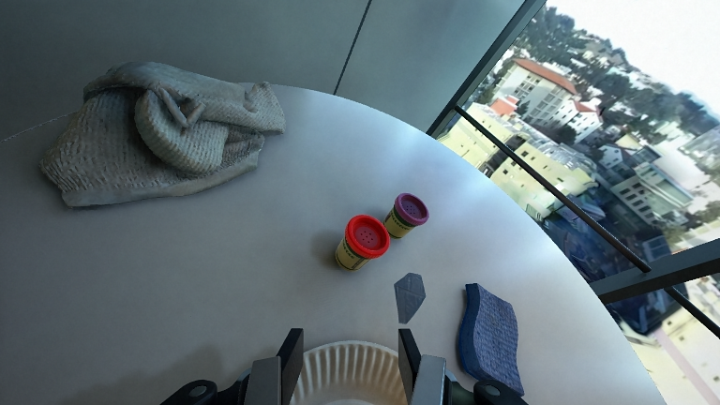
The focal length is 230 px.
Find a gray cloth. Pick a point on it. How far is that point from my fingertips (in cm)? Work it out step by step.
Where the fingertips would meet: pixel (351, 342), depth: about 13.8 cm
Gray cloth: pixel (110, 161), depth: about 22.1 cm
Ahead = object depth - fingertip depth = 22.1 - 13.8 = 8.3 cm
Right of the fingertips: about -23.2 cm
Down from the fingertips: about -12.2 cm
Distance = sqrt(ahead^2 + right^2 + down^2) = sqrt(8.3^2 + (-23.2)^2 + (-12.2)^2) = 27.5 cm
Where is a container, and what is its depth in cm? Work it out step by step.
Position in the image: (356, 260)
Edge pixels: (337, 246), (361, 267)
Apparent size = sqrt((361 - 337)^2 + (267 - 246)^2) = 32 px
True size: about 3.7 cm
Distance from the camera = focal length * true size / apparent size = 230 * 3.7 / 32 = 26.6 cm
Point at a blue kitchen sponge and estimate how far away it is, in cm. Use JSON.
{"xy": [480, 341], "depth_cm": 26.8}
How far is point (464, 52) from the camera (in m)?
1.207
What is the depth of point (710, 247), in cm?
108.5
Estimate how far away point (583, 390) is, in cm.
31.5
